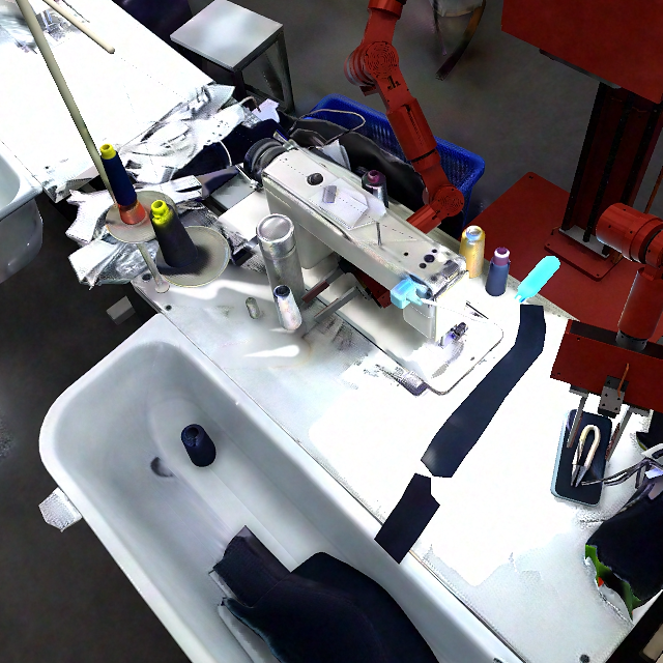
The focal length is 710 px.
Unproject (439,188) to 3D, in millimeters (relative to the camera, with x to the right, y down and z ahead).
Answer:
(193, -256, 1266)

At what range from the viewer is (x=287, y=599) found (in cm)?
120.0

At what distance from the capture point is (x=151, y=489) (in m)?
1.404

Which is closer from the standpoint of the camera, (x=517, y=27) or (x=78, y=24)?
(x=78, y=24)

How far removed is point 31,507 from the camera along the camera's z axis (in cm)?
188.0

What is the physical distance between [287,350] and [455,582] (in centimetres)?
48.3

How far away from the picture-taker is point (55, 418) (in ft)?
4.162

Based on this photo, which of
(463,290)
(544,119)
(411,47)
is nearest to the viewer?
(463,290)

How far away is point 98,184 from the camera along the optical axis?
7.984ft

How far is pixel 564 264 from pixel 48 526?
1494 millimetres

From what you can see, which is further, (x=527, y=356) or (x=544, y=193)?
(x=544, y=193)

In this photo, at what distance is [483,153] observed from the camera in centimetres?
244.7

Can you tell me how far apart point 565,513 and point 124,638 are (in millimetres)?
1131

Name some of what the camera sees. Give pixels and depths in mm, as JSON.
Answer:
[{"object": "white thread cone", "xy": [285, 307], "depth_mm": 1230}]

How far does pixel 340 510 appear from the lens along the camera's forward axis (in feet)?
3.655

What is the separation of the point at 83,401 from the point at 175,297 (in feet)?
0.835

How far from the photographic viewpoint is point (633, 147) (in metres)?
1.530

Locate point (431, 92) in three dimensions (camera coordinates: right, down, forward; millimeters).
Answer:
(372, -889, 2646)
